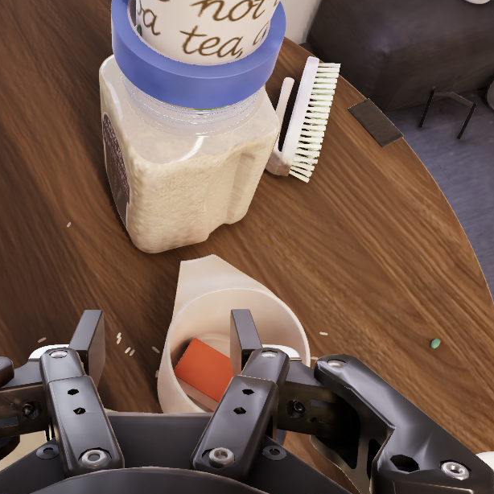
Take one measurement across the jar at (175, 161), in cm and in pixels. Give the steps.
Actual span ~ 11.8 cm
Edges: (103, 148), (260, 178)
Span in the image = sqrt((260 - 103)**2 + (178 - 148)**2) = 160 px
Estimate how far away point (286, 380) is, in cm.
15.8
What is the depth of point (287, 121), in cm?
50.2
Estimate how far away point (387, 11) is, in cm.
129.6
